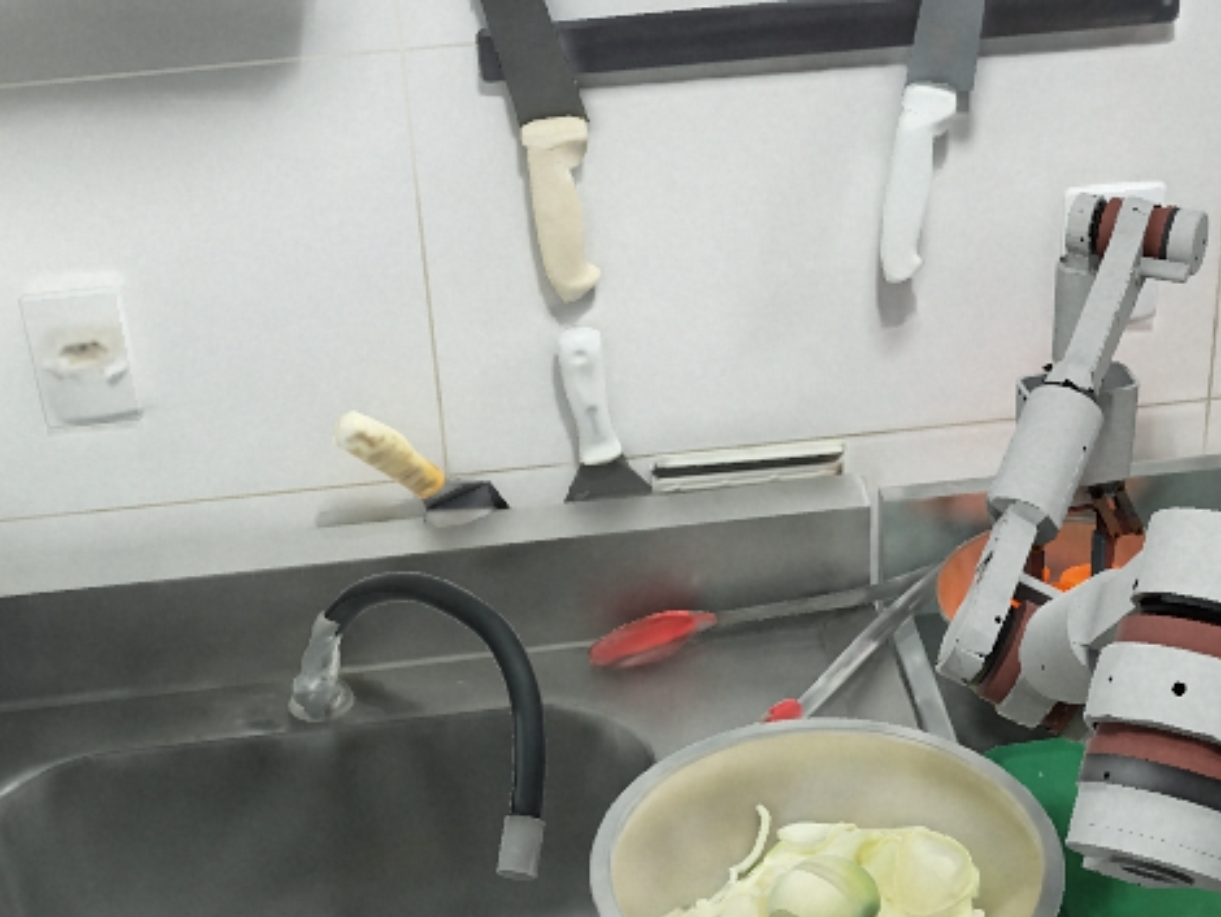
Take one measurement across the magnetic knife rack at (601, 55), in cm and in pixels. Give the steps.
Physical size ≈ 25.9 cm
Edges: (561, 48), (916, 17)
Size in pixels = √((916 − 561)² + (48 − 17)²) = 356 px
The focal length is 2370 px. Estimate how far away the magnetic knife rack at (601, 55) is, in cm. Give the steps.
Depth = focal length × physical size / size in pixels = 2370 × 25.9 / 356 = 172.4 cm
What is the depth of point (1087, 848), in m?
1.12
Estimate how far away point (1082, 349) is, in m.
1.62
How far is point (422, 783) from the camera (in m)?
1.92
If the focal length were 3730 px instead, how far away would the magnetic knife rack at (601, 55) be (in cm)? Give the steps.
Depth = focal length × physical size / size in pixels = 3730 × 25.9 / 356 = 271.4 cm
